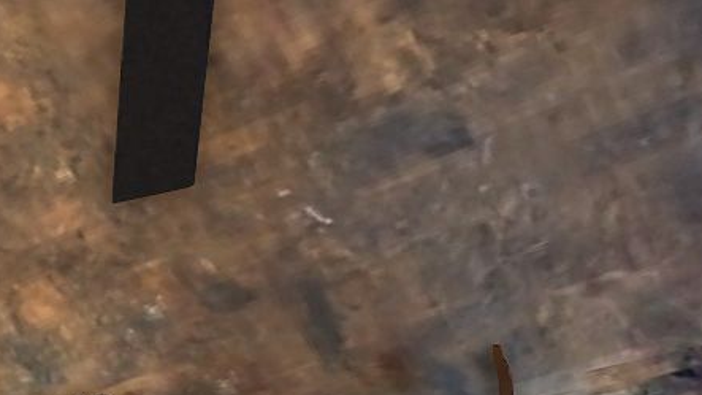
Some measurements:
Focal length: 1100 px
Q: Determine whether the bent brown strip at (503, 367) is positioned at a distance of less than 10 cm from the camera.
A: no
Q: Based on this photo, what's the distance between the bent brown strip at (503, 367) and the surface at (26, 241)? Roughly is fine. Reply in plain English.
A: Around 10 cm, point to point.
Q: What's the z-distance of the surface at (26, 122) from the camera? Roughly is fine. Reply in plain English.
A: Approximately 22 cm.
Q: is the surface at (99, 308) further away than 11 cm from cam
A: yes
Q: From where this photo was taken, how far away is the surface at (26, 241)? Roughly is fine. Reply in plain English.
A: Roughly 23 cm.
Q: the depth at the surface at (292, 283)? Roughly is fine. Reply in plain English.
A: I'd estimate 23 cm.
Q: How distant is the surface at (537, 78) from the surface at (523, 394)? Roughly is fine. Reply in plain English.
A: I'd say 7 cm.
